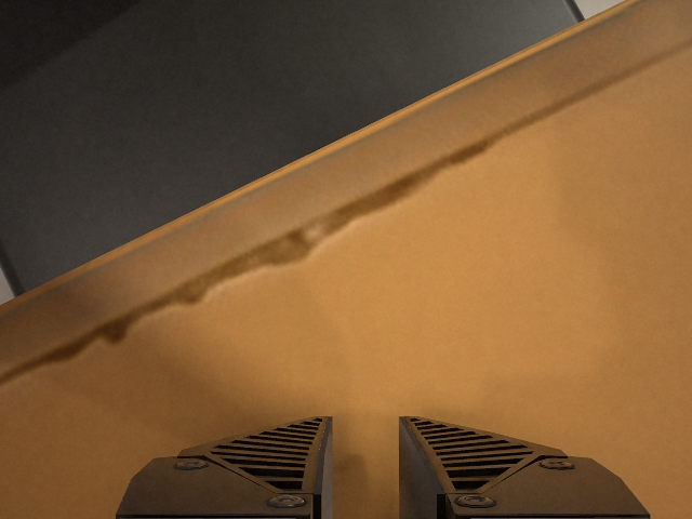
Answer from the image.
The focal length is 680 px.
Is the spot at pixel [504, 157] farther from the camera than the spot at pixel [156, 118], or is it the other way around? spot at pixel [156, 118]
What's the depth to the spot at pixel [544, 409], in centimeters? 17.4
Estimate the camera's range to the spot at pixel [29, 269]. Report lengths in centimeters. 59.4
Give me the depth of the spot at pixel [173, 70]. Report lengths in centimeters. 61.1
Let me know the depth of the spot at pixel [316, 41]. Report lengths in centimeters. 61.4
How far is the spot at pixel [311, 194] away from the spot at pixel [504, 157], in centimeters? 5.2
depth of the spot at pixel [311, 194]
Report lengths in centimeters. 17.9
